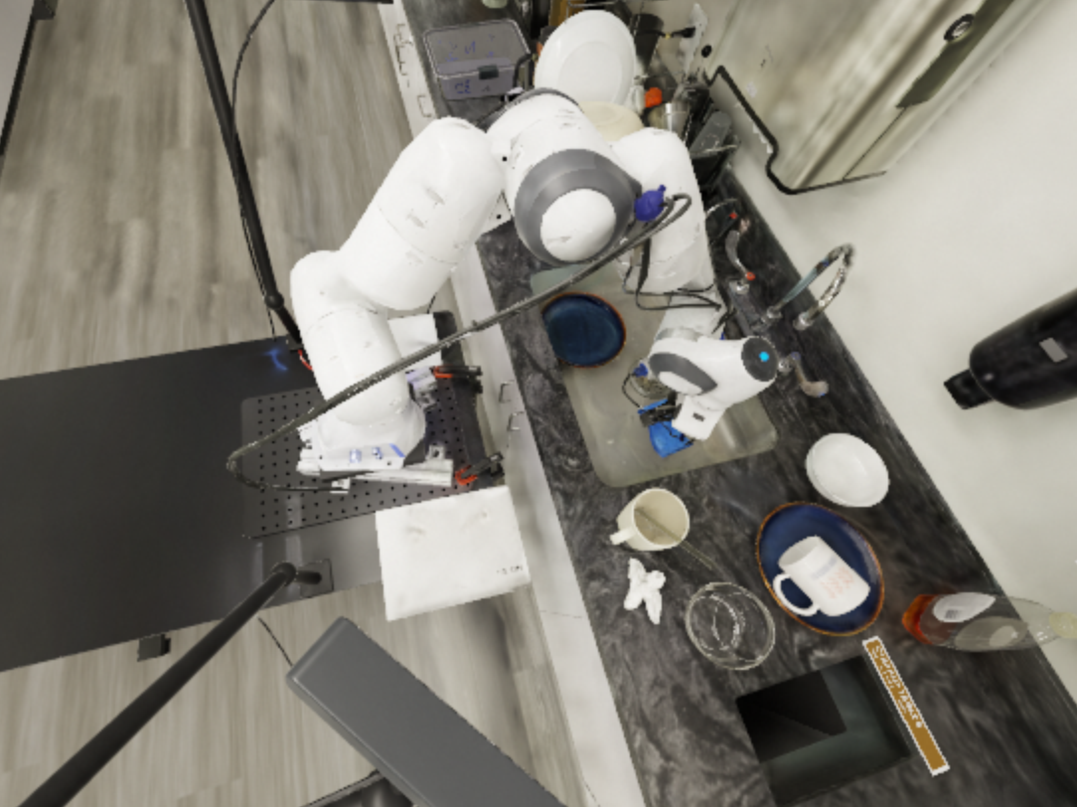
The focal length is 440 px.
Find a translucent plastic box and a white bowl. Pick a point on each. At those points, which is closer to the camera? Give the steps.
Translucent plastic box: pixel (456, 64), depth: about 117.9 cm
White bowl: pixel (863, 484), depth: about 83.5 cm
Compare the depths: 83.5 < 117.9
Answer: white bowl
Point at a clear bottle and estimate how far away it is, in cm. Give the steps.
Position in the image: (1018, 621)
Edges: (980, 592), (980, 651)
Apparent size = 651 - 592 = 59 px
Physical size: about 8.6 cm
Distance = focal length * physical size / apparent size = 440 * 8.6 / 59 = 64.1 cm
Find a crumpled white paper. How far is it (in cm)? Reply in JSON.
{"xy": [640, 589], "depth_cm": 72.8}
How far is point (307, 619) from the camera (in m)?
1.487
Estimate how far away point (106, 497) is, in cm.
88.2
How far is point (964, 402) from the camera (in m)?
0.608
